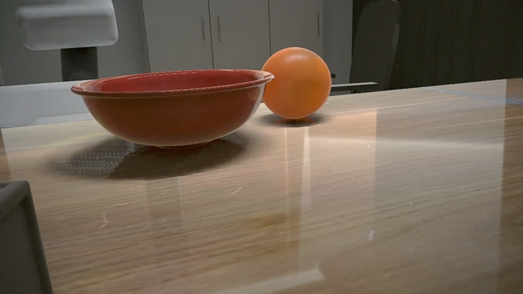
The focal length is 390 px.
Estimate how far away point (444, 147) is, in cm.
29.3
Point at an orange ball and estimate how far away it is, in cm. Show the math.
Location: (293, 93)
Opposite edges: (295, 47), (297, 118)
Apparent size = √((297 - 295)² + (118 - 47)²) = 71 px
Actual size ≈ 7.1 cm
Distance from the camera = focal length · actual size / apparent size = 390 · 7.1 / 71 = 39.0 cm
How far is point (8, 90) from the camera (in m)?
0.696
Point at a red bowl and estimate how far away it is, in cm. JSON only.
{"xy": [131, 109], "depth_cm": 26.4}
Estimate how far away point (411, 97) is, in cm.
51.5
